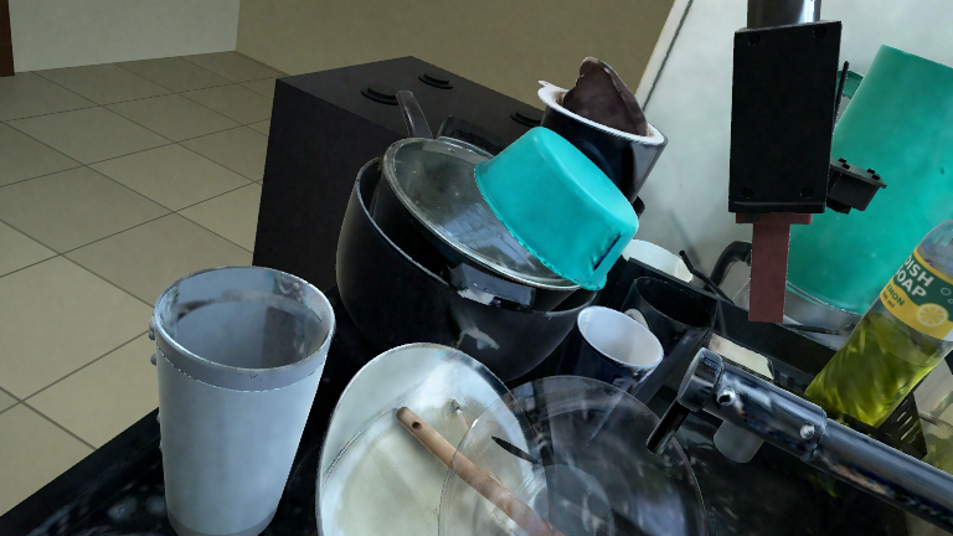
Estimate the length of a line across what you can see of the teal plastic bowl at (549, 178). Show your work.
Actual size ≈ 14.6 cm
Edges: (503, 149), (615, 260)
Apparent size = sqrt((615 - 503)^2 + (260 - 149)^2) = 158 px
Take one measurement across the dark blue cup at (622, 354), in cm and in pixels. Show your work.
Actual size ≈ 7.6 cm
Edges: (568, 337), (656, 366)
Apparent size = sqrt((656 - 568)^2 + (366 - 337)^2) = 93 px
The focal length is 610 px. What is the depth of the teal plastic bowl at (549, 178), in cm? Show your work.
Distance from the camera = focal length * actual size / apparent size = 610 * 14.6 / 158 = 56.4 cm
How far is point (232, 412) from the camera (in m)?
0.311
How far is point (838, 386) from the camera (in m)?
0.499
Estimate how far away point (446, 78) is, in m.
1.484
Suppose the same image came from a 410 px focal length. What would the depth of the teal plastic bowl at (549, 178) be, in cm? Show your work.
Distance from the camera = focal length * actual size / apparent size = 410 * 14.6 / 158 = 37.9 cm
